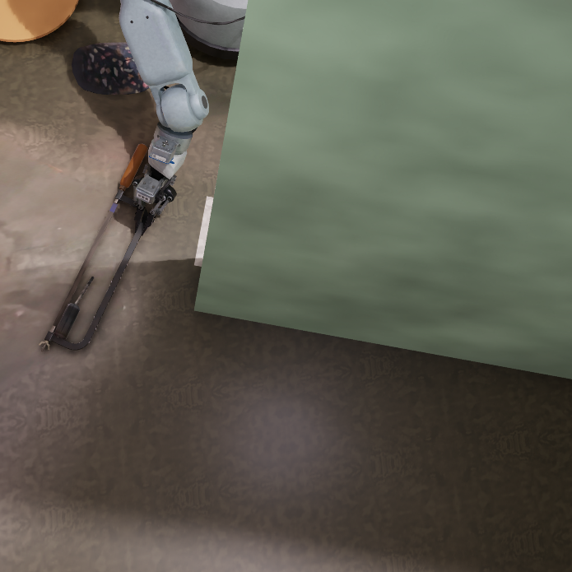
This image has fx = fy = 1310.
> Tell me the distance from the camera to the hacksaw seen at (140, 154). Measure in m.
approximately 2.80 metres
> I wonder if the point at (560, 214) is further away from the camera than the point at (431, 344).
no
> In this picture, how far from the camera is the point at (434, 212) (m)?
approximately 2.03 metres
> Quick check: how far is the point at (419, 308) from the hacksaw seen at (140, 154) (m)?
approximately 0.72 metres
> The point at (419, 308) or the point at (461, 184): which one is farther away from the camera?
the point at (419, 308)
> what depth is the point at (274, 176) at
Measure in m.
approximately 1.99 metres
